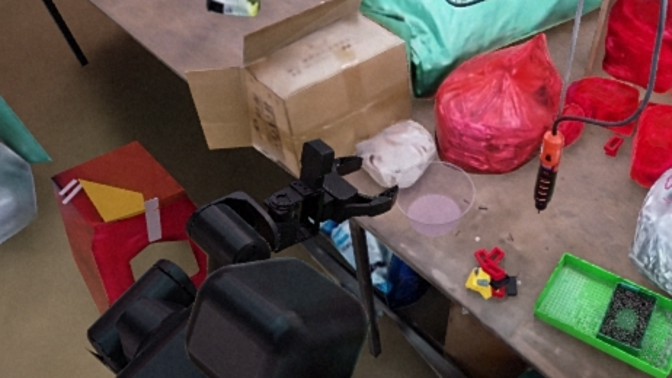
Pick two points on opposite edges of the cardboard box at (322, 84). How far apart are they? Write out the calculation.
Actual size ~ 50.3 cm
Edges: (205, 134), (405, 49)
Size in pixels = sqrt((405 - 205)**2 + (134 - 49)**2) = 217 px
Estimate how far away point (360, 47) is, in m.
1.477
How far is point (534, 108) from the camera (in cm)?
147.4
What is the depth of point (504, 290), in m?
1.322
